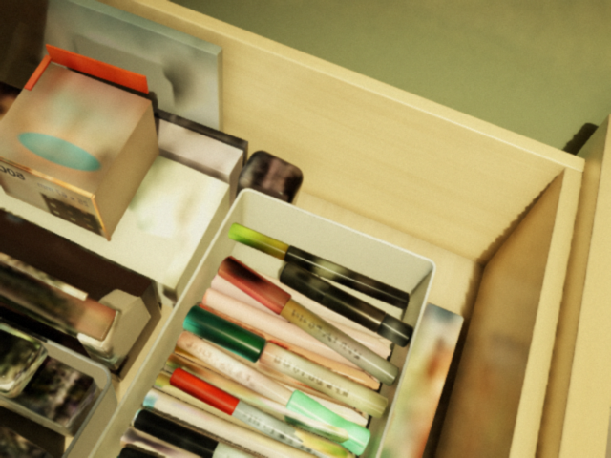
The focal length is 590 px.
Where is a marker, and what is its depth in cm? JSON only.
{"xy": [241, 339], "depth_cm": 36.6}
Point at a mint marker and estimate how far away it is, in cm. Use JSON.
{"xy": [313, 409], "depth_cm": 36.6}
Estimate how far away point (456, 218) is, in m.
0.45
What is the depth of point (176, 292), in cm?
40.3
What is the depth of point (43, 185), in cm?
37.9
